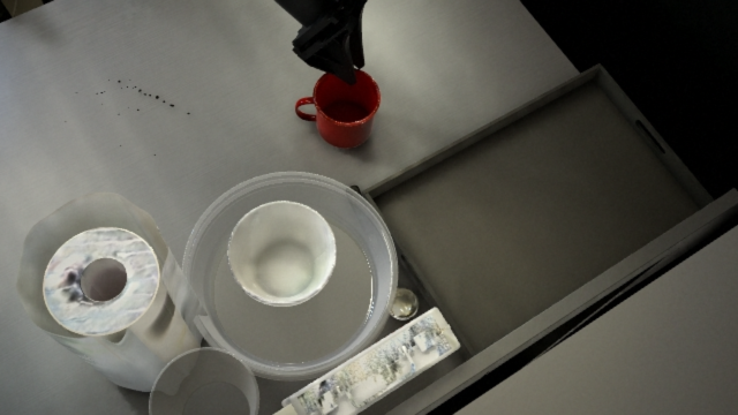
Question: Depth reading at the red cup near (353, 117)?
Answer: approx. 1097 mm

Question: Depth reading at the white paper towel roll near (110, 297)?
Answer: approx. 787 mm

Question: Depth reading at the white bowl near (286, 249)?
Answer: approx. 983 mm

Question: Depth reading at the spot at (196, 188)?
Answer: approx. 1040 mm

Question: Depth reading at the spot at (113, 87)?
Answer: approx. 1093 mm

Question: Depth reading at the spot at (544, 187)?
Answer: approx. 1070 mm

